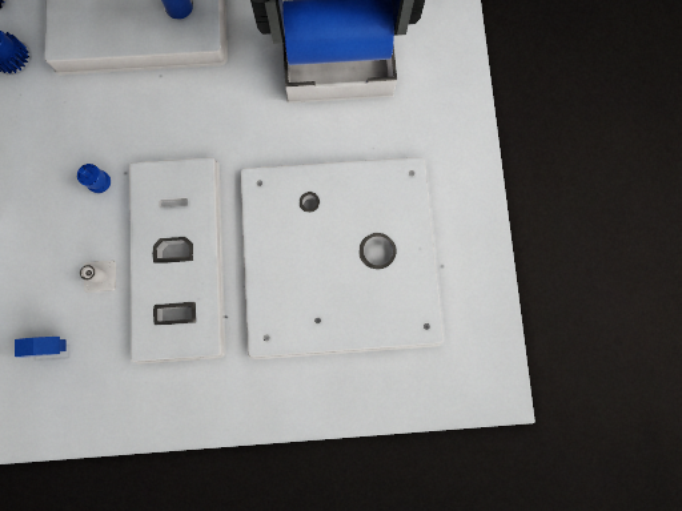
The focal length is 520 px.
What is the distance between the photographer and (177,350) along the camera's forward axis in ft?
0.96

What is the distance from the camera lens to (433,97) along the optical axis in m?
0.33

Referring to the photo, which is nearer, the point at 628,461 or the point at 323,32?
the point at 323,32

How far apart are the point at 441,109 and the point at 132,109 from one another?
191mm

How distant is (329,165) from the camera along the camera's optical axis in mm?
311

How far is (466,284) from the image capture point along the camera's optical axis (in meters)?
0.31

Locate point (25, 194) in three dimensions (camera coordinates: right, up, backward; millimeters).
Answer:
(-189, 36, -314)

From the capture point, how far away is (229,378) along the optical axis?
298 mm

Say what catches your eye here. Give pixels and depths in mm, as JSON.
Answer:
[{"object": "narrow blue block", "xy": [45, 342], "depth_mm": 281}, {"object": "short blue peg", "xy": [99, 181], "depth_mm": 303}]

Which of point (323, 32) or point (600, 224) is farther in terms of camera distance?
point (600, 224)

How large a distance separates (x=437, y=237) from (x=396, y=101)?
8.9cm

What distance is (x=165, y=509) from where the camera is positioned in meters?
0.29

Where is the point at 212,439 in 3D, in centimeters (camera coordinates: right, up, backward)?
(-7.2, -10.3, -29.2)

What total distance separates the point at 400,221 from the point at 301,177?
6.4 centimetres

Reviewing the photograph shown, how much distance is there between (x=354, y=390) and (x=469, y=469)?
0.08m

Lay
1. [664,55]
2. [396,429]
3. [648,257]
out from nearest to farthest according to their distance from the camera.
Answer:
[396,429] → [648,257] → [664,55]

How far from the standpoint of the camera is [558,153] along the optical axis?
33.0 cm

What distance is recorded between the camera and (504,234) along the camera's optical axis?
314 mm
